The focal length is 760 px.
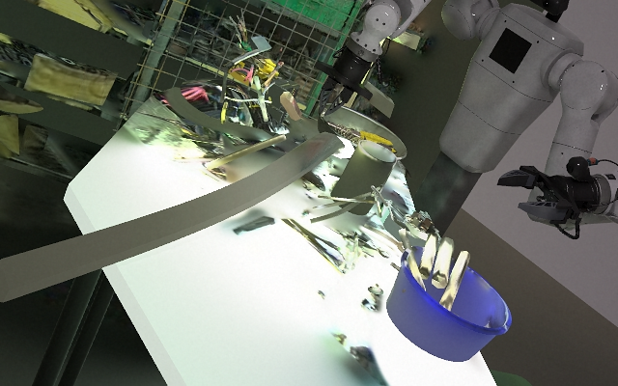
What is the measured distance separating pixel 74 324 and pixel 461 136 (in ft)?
3.589

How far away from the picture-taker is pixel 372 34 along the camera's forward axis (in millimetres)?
1657

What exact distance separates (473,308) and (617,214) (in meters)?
0.362

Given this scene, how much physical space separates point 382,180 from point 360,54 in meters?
0.307

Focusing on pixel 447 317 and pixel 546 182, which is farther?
pixel 546 182

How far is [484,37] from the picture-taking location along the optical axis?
6.405 feet

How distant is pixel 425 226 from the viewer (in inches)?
64.10

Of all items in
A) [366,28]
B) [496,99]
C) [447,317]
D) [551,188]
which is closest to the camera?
[447,317]

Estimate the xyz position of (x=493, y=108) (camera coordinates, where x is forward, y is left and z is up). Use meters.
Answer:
(1.918, -0.465, 0.212)

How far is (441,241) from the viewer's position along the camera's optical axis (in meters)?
1.393

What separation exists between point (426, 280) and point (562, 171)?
577mm

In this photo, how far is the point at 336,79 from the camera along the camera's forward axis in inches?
68.58

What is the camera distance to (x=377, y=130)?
6.576 ft

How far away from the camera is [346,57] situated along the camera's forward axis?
1.706 meters

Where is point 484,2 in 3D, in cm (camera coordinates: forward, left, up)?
(198.6, -45.6, 49.6)

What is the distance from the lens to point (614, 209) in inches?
58.62

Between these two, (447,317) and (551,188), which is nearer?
(447,317)
